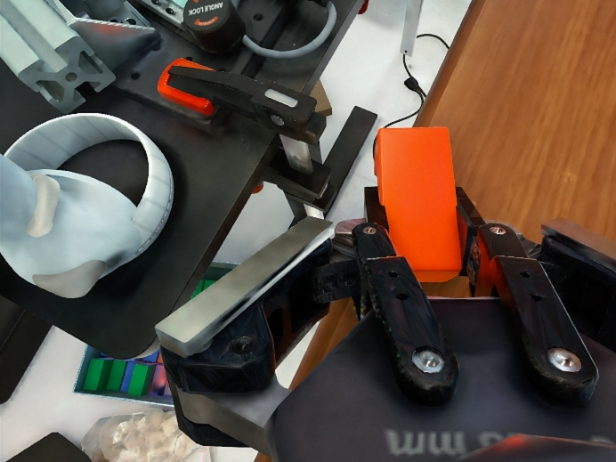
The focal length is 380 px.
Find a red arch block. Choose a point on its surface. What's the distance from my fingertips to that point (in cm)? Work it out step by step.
Where the fingertips would meet: pixel (409, 206), depth: about 16.9 cm
Red arch block: pixel (426, 238), depth: about 14.2 cm
Forward = object depth - fingertip depth = 14.2 - 16.9 = -2.7 cm
Right of the fingertips: about 0.1 cm
Down from the fingertips: about 1.2 cm
Total distance = sqrt(forward^2 + right^2 + down^2) = sqrt((-2.7)^2 + 0.1^2 + 1.2^2) = 3.0 cm
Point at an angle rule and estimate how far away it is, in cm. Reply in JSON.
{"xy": [226, 31], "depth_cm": 23.8}
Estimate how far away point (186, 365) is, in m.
0.075
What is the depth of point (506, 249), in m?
0.112
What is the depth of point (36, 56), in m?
0.209
